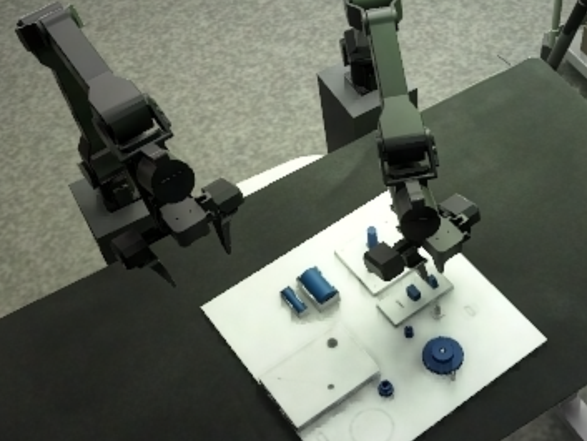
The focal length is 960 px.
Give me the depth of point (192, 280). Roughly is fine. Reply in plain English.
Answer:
Point (192, 280) appears at a camera distance of 1.6 m.
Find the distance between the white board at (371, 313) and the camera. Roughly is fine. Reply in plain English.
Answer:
The white board at (371, 313) lies at roughly 1.5 m from the camera.
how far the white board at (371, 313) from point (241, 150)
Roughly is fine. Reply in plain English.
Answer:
Taking depth into account, the white board at (371, 313) and point (241, 150) are 1.5 m apart.
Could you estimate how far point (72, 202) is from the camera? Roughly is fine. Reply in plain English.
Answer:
The image puts point (72, 202) at a depth of 2.8 m.
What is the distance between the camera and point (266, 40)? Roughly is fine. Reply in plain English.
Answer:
The image puts point (266, 40) at a depth of 3.2 m.
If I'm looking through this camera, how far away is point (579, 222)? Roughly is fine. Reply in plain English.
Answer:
Relative to the camera, point (579, 222) sits at a depth of 1.6 m.
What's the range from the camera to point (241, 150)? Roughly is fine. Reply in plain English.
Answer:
Point (241, 150) is at a depth of 2.9 m.
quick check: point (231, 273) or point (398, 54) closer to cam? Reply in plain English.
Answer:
Between point (231, 273) and point (398, 54), the one more in the foreground is point (398, 54).
